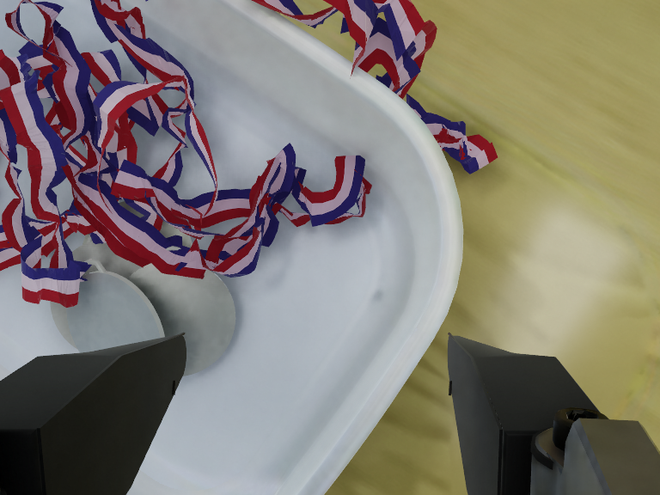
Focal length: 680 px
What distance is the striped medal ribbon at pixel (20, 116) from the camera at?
7.5 inches
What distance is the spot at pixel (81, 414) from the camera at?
3.3 inches
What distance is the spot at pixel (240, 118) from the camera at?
9.2 inches
